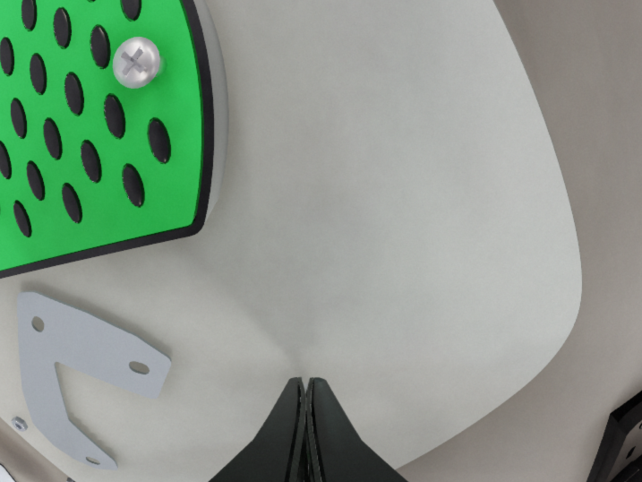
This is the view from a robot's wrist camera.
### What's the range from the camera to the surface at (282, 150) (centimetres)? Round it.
8

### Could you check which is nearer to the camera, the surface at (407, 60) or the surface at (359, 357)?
surface at (407, 60)

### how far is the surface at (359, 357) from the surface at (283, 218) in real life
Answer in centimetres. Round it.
5

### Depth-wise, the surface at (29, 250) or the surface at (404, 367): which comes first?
surface at (29, 250)

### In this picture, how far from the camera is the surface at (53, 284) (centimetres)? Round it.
9

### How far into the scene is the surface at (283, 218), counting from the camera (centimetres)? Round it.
9

